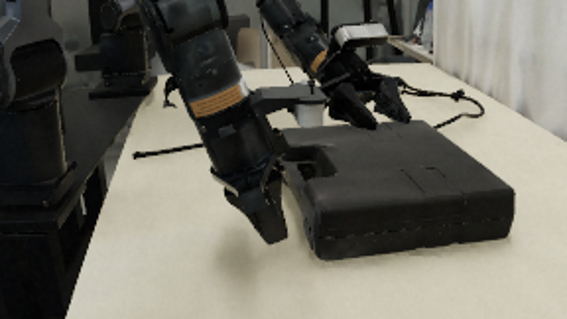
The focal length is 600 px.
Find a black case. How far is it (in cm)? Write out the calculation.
Location: (382, 191)
Edge pixels: (293, 195), (503, 179)
Size in pixels = √((503 - 293)² + (195 - 179)²) = 211 px
Real size ≈ 22.2 cm
Depth = focal length · real size / size in pixels = 600 · 22.2 / 211 = 63.1 cm
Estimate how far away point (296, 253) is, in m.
0.594
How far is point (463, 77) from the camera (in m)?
1.318
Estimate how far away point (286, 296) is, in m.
0.521
